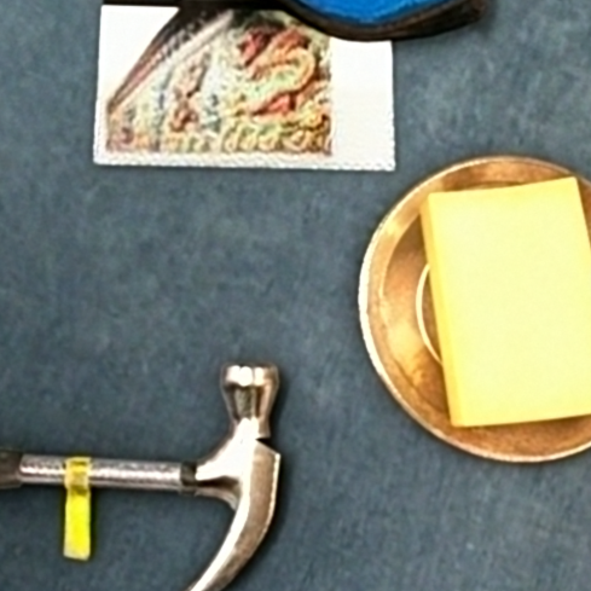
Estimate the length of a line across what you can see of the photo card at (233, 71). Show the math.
Real size ≈ 14.2 cm
Endpoints: (99, 69), (391, 75)
Size in pixels = sqrt((391 - 99)^2 + (75 - 69)^2) = 292 px
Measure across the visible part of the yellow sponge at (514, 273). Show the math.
Real size ≈ 10.1 cm
Endpoints: (502, 188), (537, 420)
Size in pixels = sqrt((537 - 502)^2 + (420 - 188)^2) = 235 px
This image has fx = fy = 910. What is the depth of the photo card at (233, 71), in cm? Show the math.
Depth = focal length * real size / size in pixels = 910 * 14.2 / 292 = 44.3 cm
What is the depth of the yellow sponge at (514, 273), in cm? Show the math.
Depth = focal length * real size / size in pixels = 910 * 10.1 / 235 = 39.1 cm
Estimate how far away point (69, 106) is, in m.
0.44
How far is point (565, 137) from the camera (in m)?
0.45
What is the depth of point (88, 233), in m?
0.42
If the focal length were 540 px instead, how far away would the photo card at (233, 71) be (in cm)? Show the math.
Depth = focal length * real size / size in pixels = 540 * 14.2 / 292 = 26.3 cm
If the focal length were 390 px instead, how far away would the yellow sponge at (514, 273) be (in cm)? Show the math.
Depth = focal length * real size / size in pixels = 390 * 10.1 / 235 = 16.8 cm
